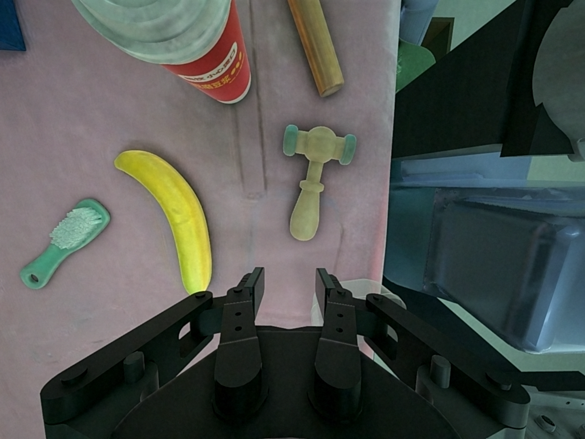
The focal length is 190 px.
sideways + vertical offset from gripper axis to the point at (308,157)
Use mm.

19 right, 108 up

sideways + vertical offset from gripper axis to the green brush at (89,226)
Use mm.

241 left, 32 up

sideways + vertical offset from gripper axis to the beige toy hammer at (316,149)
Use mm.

26 right, 113 up

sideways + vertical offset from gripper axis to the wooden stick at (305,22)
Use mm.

14 right, 224 up

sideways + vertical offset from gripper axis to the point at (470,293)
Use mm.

313 right, 98 down

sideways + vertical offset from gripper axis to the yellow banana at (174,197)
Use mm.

122 left, 66 up

